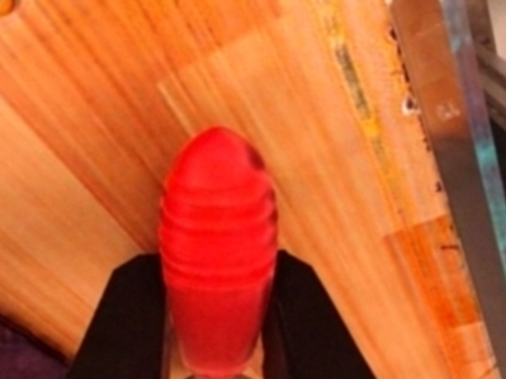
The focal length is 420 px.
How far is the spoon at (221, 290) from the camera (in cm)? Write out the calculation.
True size ≈ 2.1 cm
Endpoints: (167, 290), (271, 290)
Size in the image = 271 - 167 = 104 px
Depth = focal length * true size / size in the image = 420 * 2.1 / 104 = 8.5 cm
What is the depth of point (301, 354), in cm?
7.2
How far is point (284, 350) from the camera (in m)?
0.073
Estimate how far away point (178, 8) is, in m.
0.081
